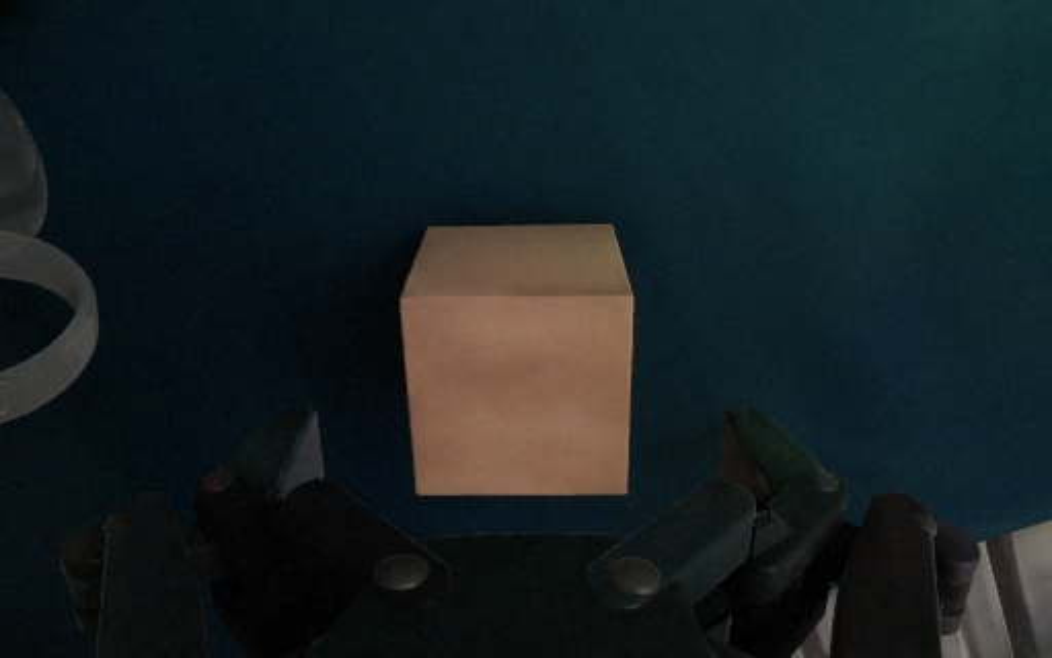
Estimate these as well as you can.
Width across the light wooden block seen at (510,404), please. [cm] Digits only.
5.8

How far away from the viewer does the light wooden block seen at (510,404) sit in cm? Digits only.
21.6

